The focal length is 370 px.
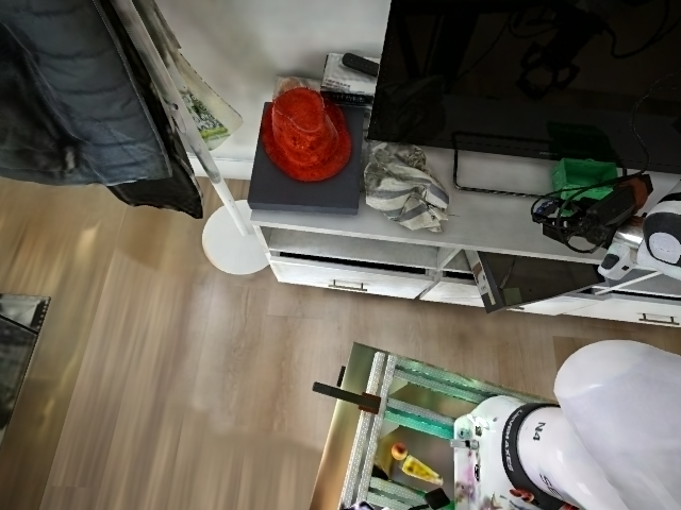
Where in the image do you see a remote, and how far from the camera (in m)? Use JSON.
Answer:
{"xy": [369, 70], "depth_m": 0.970}

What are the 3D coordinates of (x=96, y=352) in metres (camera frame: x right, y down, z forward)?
(-0.907, 0.361, 1.376)

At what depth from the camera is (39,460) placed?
49.22 inches

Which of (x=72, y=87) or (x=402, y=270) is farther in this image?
(x=402, y=270)

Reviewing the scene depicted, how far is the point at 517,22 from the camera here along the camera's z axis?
657 mm

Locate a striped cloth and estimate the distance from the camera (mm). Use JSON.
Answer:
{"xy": [409, 182], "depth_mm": 856}

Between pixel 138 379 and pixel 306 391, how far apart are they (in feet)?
2.011

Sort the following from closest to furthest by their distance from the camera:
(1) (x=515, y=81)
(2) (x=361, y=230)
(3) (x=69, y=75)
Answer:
(3) (x=69, y=75)
(1) (x=515, y=81)
(2) (x=361, y=230)

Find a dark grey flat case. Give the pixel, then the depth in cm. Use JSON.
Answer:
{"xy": [267, 187], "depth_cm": 92.1}

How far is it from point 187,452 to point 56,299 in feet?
2.569

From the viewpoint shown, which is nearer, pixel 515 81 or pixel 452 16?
pixel 452 16

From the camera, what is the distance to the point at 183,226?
1.562 meters

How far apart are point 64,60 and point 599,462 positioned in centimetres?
84.2

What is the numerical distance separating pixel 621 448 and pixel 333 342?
1163 mm

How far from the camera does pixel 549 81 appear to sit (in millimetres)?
761

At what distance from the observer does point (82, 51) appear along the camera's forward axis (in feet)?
1.857

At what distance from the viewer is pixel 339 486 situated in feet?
2.117

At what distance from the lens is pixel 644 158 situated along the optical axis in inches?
37.22

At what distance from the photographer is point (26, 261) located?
1482 mm

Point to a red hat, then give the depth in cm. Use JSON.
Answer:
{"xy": [324, 140], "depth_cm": 88.4}

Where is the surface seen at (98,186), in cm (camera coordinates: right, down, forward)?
(-105.1, -29.8, 161.0)
